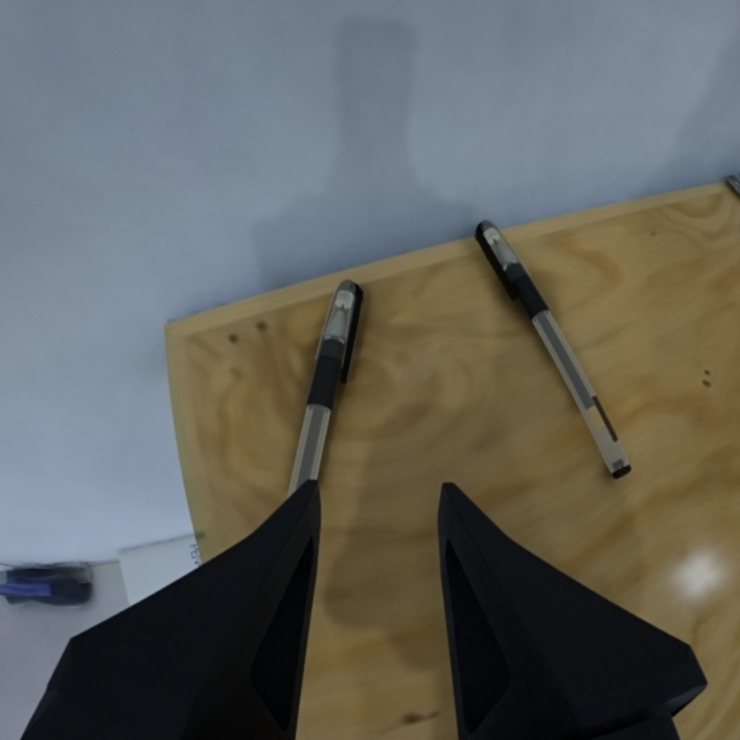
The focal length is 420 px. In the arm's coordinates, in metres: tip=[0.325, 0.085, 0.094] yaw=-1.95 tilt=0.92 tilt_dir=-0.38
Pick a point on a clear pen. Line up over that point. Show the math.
Clear pen: at (311, 435)
Spot straight below the gripper: (377, 519)
Error right in the picture ≈ -0.026 m
Error up in the picture ≈ 0.030 m
Picture right, in the arm's axes = (cos(yaw), sin(yaw)) = (cos(-1.95), sin(-1.95)) = (-0.370, -0.929)
Picture up, in the arm's axes = (-sin(yaw), cos(yaw)) = (0.929, -0.370)
Move = error right * picture right + error up * picture up = -0.026 * (-0.370, -0.929) + 0.030 * (0.929, -0.370) = (0.037, 0.013) m
Target = tip + move = (0.325, 0.085) + (0.037, 0.013) = (0.362, 0.098) m
Length of the move = sqrt(0.037^2 + 0.013^2) = 0.039 m
Lined up before moving (within 0.02 m)? 0.039 >= 0.02, so no
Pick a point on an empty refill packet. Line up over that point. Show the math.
Empty refill packet: at (733, 181)
Spot straight below the gripper: (377, 519)
Error right in the picture ≈ 0.327 m
Error up in the picture ≈ 0.252 m
Picture right, in the arm's axes = (cos(yaw), sin(yaw)) = (cos(-1.95), sin(-1.95)) = (-0.370, -0.929)
Picture up, in the arm's axes = (-sin(yaw), cos(yaw)) = (0.929, -0.370)
Move = error right * picture right + error up * picture up = 0.327 * (-0.370, -0.929) + 0.252 * (0.929, -0.370) = (0.113, -0.397) m
Target = tip + move = (0.325, 0.085) + (0.113, -0.397) = (0.438, -0.312) m
Length of the move = sqrt(0.113^2 + (-0.397)^2) = 0.413 m
Lined up before moving (within 0.02 m)? 0.413 >= 0.02, so no
